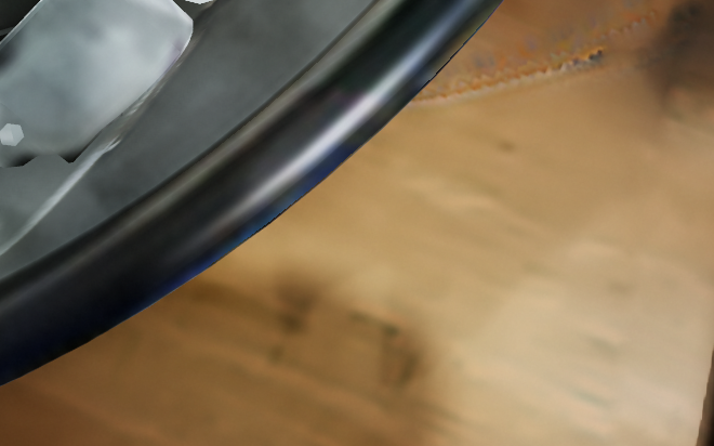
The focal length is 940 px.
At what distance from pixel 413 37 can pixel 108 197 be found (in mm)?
30

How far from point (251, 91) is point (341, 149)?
0.01 m

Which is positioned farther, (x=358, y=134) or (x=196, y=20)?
(x=196, y=20)

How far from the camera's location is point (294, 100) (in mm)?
76

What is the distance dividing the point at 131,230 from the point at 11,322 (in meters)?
0.01

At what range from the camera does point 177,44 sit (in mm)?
93

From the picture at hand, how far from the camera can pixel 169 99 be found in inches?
3.87

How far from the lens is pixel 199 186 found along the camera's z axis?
76mm

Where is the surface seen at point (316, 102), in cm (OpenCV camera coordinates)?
(-0.3, -1.0, 7.6)

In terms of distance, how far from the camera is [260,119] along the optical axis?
0.249ft

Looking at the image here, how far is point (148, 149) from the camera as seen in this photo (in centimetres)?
8.8

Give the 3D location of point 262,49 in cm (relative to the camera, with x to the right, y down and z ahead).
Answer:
(-0.9, -1.7, 9.1)

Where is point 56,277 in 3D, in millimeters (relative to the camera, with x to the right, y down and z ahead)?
(-24, 4, 76)

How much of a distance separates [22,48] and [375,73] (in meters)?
0.03

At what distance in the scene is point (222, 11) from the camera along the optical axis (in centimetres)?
11.4

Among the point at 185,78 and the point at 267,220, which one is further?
the point at 185,78

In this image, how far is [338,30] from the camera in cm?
7.8

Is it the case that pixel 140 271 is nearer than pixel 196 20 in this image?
Yes

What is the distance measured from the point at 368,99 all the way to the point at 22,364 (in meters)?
0.04

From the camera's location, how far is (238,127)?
7.7 centimetres

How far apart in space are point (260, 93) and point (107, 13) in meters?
0.02
